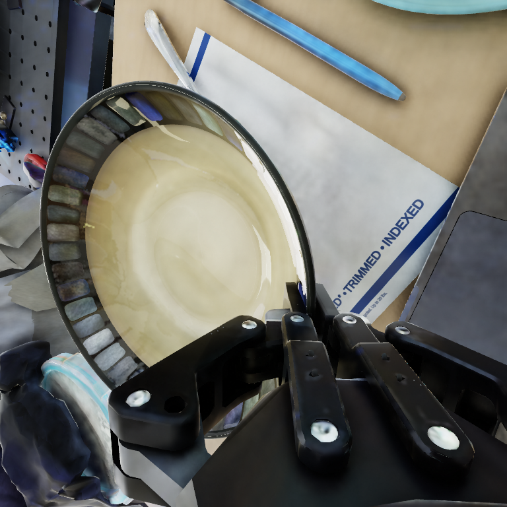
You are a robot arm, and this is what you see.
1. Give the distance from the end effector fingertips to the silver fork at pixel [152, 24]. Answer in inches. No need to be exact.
10 inches
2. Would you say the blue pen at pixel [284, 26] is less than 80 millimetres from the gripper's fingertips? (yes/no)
no
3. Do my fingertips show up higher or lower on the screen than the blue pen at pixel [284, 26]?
lower
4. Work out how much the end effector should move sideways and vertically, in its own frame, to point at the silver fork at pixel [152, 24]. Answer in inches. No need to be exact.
left by 4 inches; up by 7 inches
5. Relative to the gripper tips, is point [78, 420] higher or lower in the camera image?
lower
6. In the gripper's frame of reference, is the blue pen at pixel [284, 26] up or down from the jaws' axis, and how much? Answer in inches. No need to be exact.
up by 6 inches
